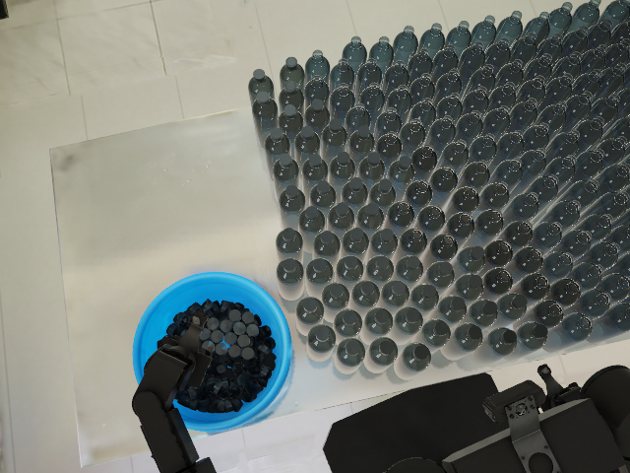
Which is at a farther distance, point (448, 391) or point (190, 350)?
point (448, 391)

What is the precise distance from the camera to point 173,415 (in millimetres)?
1136

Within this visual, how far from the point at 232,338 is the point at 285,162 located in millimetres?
421

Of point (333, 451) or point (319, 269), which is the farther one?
point (333, 451)

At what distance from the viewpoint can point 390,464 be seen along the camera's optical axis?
204.2 cm

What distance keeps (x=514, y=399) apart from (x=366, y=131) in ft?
2.26

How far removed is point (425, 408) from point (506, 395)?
3.655ft

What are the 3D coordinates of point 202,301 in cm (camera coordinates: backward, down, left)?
(-152.0, 15.2, 26.7)

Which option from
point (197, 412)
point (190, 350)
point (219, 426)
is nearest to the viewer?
point (190, 350)

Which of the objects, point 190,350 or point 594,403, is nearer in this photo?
point 594,403

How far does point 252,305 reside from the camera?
4.956 feet

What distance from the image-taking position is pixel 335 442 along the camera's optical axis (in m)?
2.06

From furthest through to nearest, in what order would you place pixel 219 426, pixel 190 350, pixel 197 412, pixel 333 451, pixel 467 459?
pixel 333 451
pixel 197 412
pixel 219 426
pixel 190 350
pixel 467 459

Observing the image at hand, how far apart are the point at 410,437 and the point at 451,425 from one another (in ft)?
0.45

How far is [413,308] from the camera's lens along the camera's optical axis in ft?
4.35

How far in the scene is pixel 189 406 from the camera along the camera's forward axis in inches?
55.66

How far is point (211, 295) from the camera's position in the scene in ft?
4.93

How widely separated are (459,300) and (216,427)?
572 mm

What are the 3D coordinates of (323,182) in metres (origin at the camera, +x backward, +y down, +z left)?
(-1.410, -0.118, -0.018)

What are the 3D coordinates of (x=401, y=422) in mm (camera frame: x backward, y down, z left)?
(-2081, 602, -279)

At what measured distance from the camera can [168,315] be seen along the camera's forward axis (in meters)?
1.47

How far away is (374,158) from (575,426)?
682 mm

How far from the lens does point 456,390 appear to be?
6.926 ft
